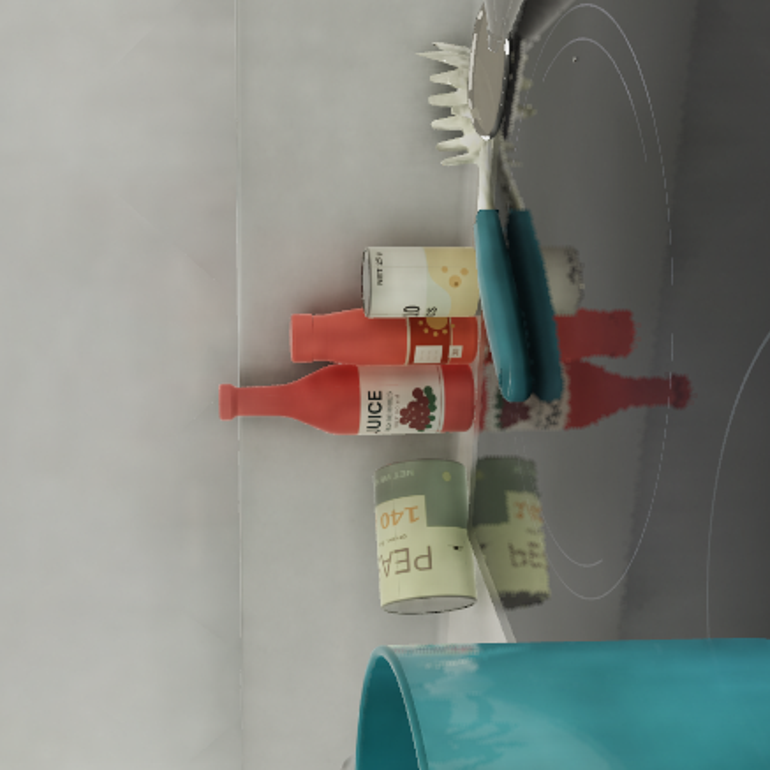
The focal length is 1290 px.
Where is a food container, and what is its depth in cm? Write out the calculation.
Pixel: (446, 273)
Endpoints: (422, 247), (422, 317)
Apparent size = 317 − 247 = 70 px
Actual size ≈ 2.9 cm
Distance = focal length × actual size / apparent size = 1290 × 2.9 / 70 = 53.4 cm
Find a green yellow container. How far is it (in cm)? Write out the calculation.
Pixel: (422, 527)
Endpoints: (417, 459), (430, 612)
Apparent size = √((430 − 417)² + (612 − 459)²) = 154 px
Actual size ≈ 6.9 cm
Distance = focal length × actual size / apparent size = 1290 × 6.9 / 154 = 57.8 cm
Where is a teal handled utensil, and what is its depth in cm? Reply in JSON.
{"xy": [506, 363], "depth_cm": 43.3}
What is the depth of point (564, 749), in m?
0.179
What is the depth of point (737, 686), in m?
0.196
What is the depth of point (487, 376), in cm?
50.7
